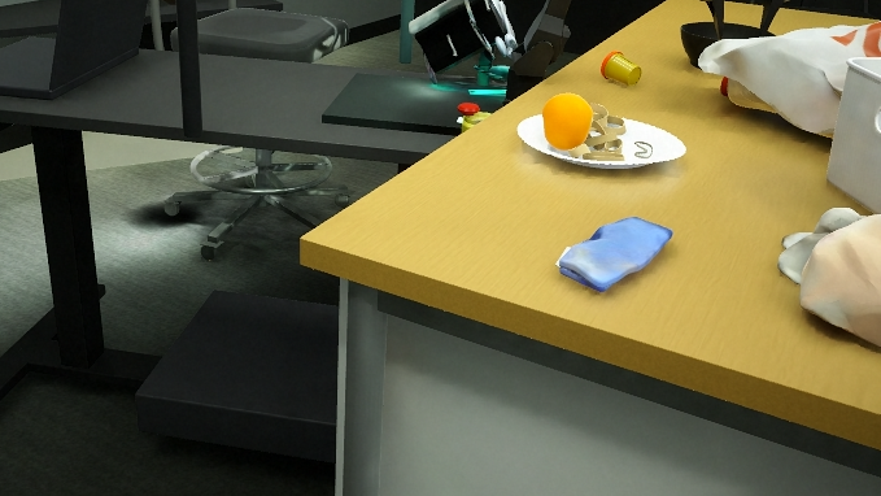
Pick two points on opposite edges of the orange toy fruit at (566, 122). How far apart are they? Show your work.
Actual span ~ 6.3 cm
Edge pixels: (543, 122), (591, 122)
Apparent span = 591 - 543 = 48 px
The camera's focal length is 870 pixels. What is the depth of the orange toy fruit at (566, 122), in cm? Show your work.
Depth = focal length * actual span / apparent span = 870 * 6.3 / 48 = 114.2 cm
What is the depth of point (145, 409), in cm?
176.0
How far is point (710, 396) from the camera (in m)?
0.759
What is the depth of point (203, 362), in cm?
185.7
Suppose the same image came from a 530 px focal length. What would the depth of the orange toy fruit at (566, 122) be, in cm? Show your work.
Depth = focal length * actual span / apparent span = 530 * 6.3 / 48 = 69.6 cm
